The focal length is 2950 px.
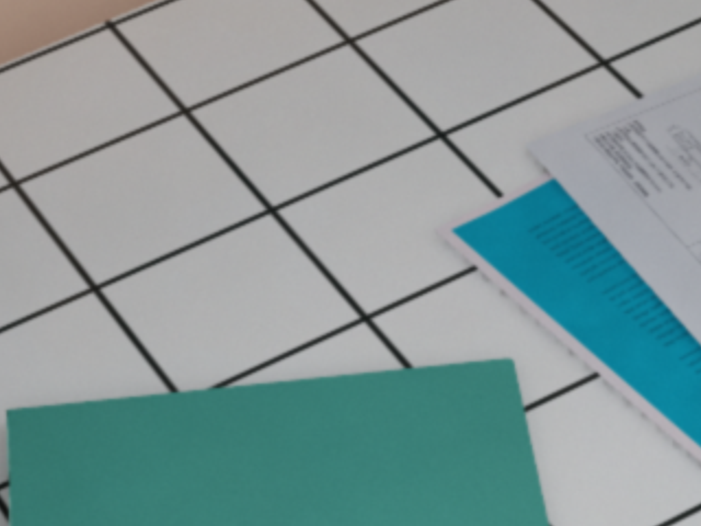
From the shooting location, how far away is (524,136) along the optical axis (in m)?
1.532

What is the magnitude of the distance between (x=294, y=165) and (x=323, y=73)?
0.077 m

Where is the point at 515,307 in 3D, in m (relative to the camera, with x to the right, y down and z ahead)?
(0.080, 0.022, 1.435)

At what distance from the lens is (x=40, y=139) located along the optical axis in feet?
5.183

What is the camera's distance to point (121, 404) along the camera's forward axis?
4.569 ft

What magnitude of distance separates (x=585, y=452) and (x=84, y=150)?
358mm

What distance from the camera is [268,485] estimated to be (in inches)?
53.07

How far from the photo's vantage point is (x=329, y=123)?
1.560 m

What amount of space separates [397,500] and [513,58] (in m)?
0.335

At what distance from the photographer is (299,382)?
1399 mm

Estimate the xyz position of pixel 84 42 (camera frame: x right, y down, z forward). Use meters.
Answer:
(-0.146, -0.121, 1.639)

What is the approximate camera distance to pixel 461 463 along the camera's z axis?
1.353 metres

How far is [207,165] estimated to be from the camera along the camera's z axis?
5.073 ft

